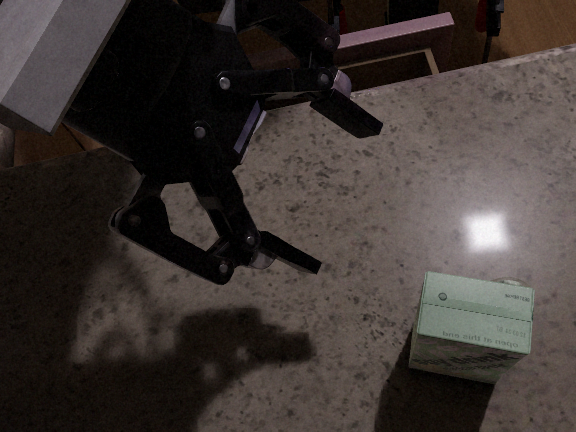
The camera is separated from the green box at (500, 308) by 348 millimeters.
From the viewpoint of this photo, the point at (457, 35) is 1643 millimeters away.
The depth of the point at (552, 398) is 424 millimeters.
Along the camera's viewing axis, the point at (563, 38) is 1595 millimeters out.
The photo places the point at (2, 28) at a depth of 178 millimeters.
In this image, the point at (389, 101) is behind the point at (245, 60) by roughly 256 millimeters.
Along the camera's viewing axis, the point at (152, 187) is 278 millimeters out.
As the crow flies, the point at (552, 398) to the green box at (500, 308) is 124 millimeters.
